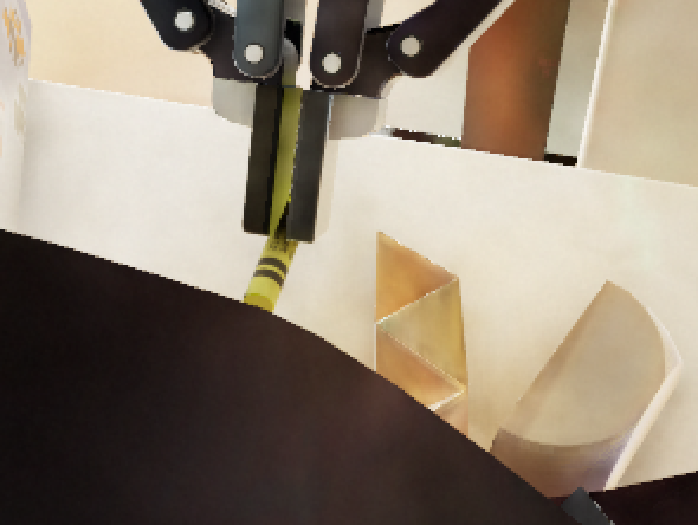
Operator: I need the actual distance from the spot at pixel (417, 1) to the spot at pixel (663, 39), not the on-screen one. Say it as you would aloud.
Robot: one hundred thirty-five centimetres
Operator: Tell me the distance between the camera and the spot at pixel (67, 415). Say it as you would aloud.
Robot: thirteen centimetres
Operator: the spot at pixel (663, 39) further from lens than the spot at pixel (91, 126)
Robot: nope
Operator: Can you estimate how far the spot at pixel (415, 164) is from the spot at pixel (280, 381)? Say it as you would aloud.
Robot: eighteen centimetres
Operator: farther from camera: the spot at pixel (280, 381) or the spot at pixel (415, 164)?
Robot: the spot at pixel (415, 164)
